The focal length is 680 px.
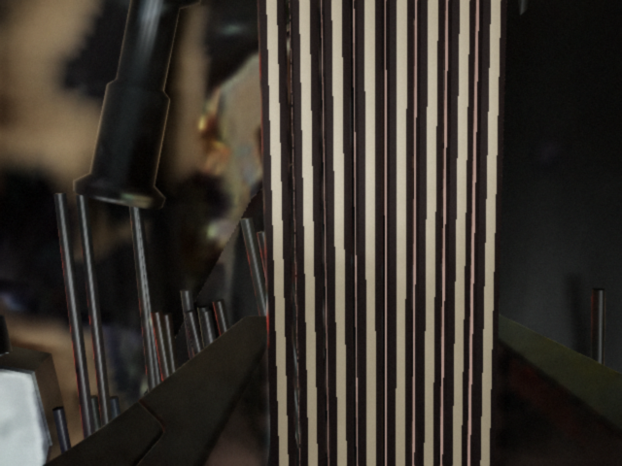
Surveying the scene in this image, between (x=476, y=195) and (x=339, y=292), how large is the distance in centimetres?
2.2

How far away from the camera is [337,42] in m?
0.084

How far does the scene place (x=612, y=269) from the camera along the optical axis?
188 mm

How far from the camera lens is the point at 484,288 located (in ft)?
0.295

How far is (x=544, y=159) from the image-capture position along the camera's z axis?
0.191 metres

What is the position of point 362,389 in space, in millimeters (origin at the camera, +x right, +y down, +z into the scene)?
(7, 21, 91)

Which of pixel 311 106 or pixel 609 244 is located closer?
pixel 311 106

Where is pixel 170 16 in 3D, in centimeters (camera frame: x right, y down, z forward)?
(-4.0, -6.1, 19.4)

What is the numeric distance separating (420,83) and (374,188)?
0.014 metres

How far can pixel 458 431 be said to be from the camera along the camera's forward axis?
9.3 cm

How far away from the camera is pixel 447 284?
0.295 feet

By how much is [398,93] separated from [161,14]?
12.8cm

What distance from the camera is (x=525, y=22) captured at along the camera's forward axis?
7.63 inches

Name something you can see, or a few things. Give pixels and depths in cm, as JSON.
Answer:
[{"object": "thin dark rod", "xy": [333, 63], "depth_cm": 8.4}]

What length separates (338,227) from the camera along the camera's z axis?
8.7cm

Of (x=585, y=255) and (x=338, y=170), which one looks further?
(x=585, y=255)

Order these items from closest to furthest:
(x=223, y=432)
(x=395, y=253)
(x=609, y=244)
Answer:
(x=223, y=432) < (x=395, y=253) < (x=609, y=244)

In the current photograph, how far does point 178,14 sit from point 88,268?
7.8 centimetres
